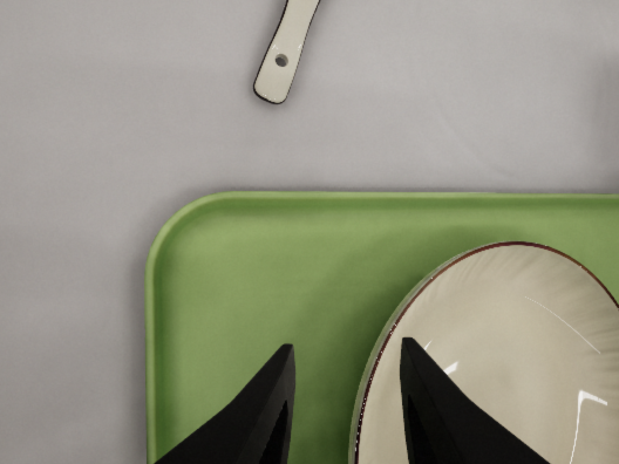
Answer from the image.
Input: Could you tell me how far apart the point at 430,232 and the white ceramic spoon at 294,26 really are? Tell me briefly.
Output: It comes to 12.5 centimeters.
Input: Can you estimate how far the point at 489,272 is from the point at 223,334? Tell me briefly.
Output: That's roughly 13.4 centimeters.
Input: how about the white ceramic spoon at 294,26, is it farther than 40 centimeters from the camera
Output: no
Input: In three-dimensional space, how far apart are the point at 475,346 and the point at 584,410? Tell me briefly.
Output: About 8.5 centimeters apart.
